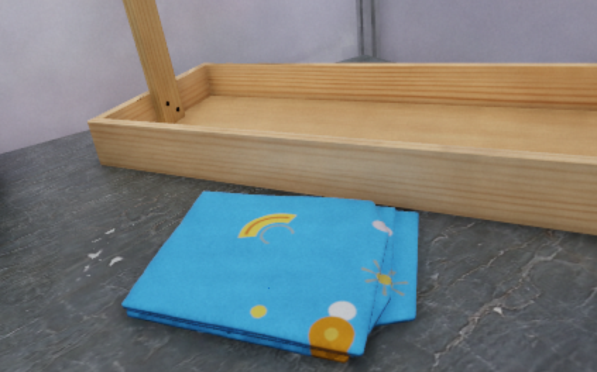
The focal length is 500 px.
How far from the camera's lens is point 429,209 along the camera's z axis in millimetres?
410

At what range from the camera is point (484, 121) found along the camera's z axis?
21.08 inches

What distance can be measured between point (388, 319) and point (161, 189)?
28.2 centimetres

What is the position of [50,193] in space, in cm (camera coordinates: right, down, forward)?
(-26.7, 0.9, 51.6)

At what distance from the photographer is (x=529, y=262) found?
0.347 metres

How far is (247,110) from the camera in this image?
65.1cm

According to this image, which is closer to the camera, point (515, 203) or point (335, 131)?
point (515, 203)

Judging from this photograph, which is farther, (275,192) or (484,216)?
(275,192)

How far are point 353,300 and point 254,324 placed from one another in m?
0.061

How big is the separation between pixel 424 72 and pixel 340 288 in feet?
1.146

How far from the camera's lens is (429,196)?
0.405 metres

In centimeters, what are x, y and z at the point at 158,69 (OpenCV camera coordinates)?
(-17.3, -14.4, 59.9)

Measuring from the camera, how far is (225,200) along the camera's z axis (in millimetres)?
430

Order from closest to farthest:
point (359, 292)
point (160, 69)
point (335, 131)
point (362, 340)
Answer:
point (362, 340) < point (359, 292) < point (335, 131) < point (160, 69)

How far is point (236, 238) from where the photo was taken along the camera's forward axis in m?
0.377

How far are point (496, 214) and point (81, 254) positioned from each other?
1.095ft

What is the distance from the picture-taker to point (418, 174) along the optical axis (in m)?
0.399
